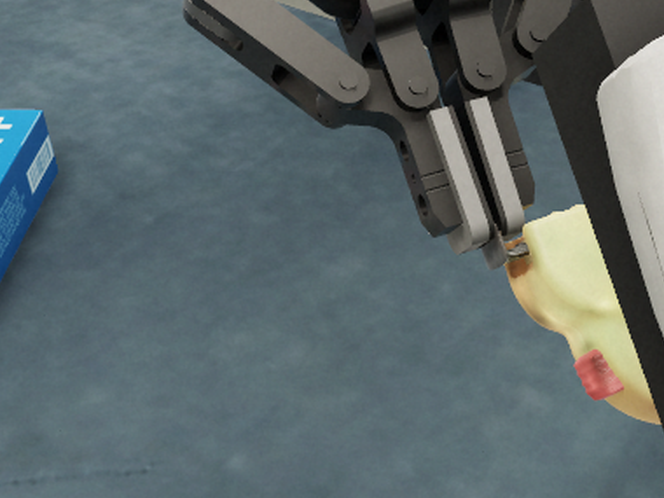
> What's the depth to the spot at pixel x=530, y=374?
approximately 55.8 centimetres
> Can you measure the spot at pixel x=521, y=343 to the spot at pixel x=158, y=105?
approximately 31.0 centimetres
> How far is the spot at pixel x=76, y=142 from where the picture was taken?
approximately 73.9 centimetres
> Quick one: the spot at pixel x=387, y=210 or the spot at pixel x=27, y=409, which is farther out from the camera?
the spot at pixel x=387, y=210
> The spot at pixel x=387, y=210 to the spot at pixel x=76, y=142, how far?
approximately 21.1 centimetres
